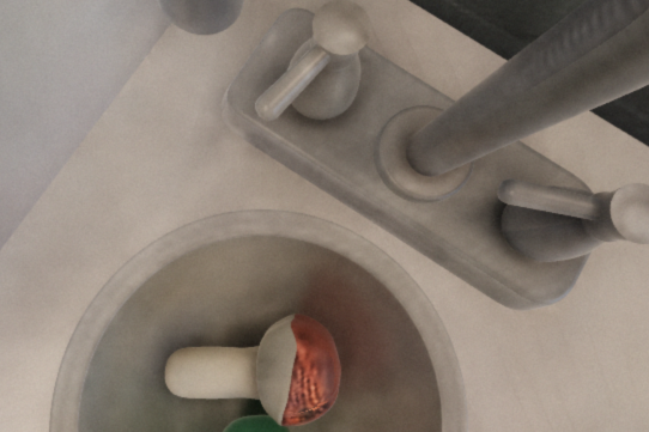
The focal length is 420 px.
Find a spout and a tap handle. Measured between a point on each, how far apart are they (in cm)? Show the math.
Spout: at (479, 125), depth ≈ 11.1 cm
Tap handle: at (337, 68), depth ≈ 13.4 cm
Difference in the image plane ≈ 4.0 cm
Depth difference = 13.4 - 11.1 = 2.3 cm
Total distance = sqrt(difference in the image plane^2 + depth difference^2) = sqrt(4.0^2 + 2.3^2) = 4.6 cm
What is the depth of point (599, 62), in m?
0.073
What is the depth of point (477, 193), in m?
0.167
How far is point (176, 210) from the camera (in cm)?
17.6
